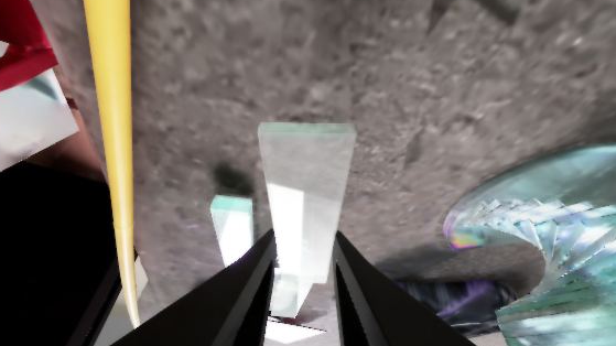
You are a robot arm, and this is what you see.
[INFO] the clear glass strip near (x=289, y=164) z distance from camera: 7.5 centimeters
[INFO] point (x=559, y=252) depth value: 15.2 centimeters
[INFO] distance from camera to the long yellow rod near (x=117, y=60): 10.2 centimeters
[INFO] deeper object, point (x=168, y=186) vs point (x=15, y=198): point (x=15, y=198)
